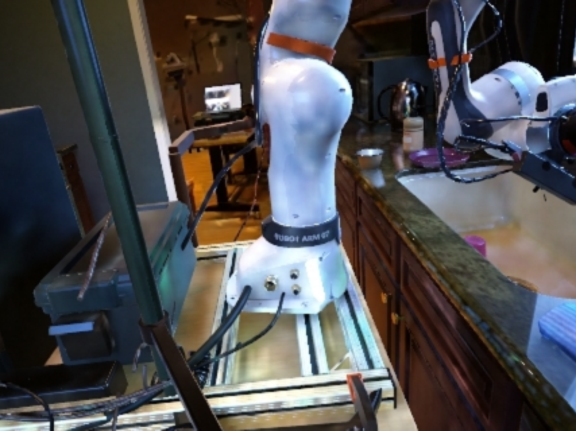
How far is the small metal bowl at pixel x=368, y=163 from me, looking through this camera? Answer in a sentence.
Its depth is about 1270 mm.
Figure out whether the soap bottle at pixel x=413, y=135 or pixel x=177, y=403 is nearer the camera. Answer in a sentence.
Pixel x=177, y=403 is the nearer one.
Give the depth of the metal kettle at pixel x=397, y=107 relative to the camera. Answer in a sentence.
I'd estimate 1739 mm.
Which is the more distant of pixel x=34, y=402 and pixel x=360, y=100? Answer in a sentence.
Pixel x=360, y=100 is further away.
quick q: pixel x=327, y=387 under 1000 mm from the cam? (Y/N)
Y
